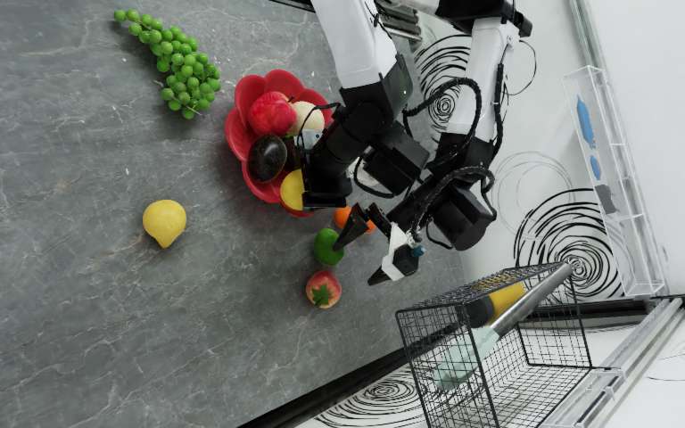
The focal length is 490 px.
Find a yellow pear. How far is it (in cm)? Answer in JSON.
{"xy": [172, 220], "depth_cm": 64.9}
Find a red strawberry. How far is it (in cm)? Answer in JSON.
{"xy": [329, 291], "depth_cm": 81.9}
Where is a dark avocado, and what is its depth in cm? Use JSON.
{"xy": [269, 166], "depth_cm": 76.6}
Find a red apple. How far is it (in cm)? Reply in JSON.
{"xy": [264, 118], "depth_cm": 79.1}
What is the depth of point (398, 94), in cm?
56.9
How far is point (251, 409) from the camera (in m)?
0.73
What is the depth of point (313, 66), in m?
0.98
